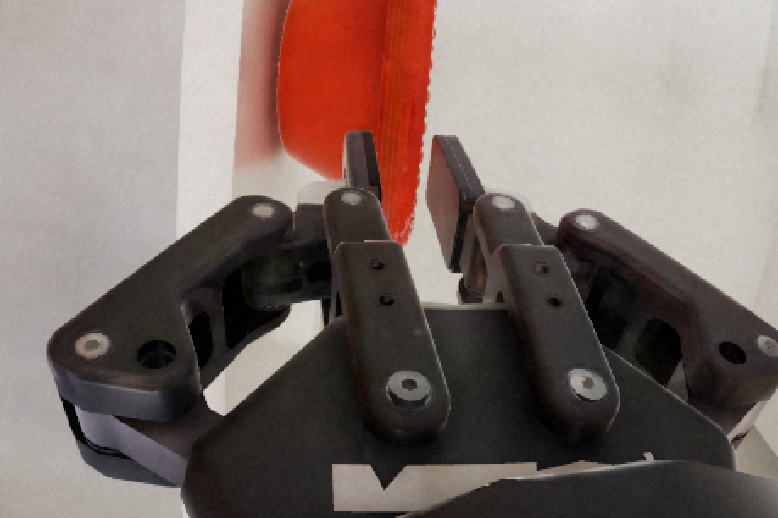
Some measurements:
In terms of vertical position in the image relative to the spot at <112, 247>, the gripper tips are further up.
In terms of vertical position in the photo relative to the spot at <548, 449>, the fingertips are further up.
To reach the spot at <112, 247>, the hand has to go left.
